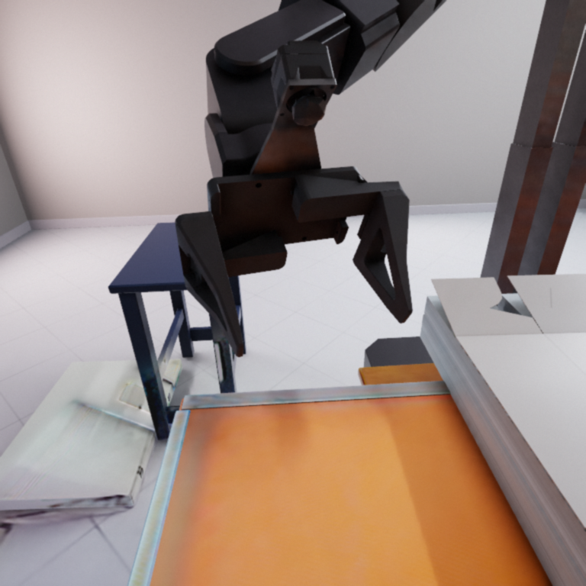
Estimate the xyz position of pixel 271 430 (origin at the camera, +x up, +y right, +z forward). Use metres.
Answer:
(-0.083, -0.013, 0.232)

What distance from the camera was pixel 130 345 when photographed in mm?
1805

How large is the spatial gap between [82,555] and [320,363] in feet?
3.303

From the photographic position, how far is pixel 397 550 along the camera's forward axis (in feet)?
0.562

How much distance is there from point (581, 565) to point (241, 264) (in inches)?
8.80

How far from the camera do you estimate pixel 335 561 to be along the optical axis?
0.168m

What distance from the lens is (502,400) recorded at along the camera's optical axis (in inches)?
7.70

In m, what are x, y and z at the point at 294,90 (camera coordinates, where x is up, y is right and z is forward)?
(0.098, 0.001, 0.186)

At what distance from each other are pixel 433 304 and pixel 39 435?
57.42 inches

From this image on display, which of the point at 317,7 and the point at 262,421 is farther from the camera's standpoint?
the point at 317,7

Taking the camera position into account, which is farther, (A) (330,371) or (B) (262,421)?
(A) (330,371)

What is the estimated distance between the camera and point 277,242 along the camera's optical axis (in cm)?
27.3

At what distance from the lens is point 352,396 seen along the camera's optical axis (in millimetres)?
254

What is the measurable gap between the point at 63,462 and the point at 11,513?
168 mm

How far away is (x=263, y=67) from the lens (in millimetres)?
307

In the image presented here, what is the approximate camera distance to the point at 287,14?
0.344 m

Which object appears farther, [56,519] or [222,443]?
[56,519]

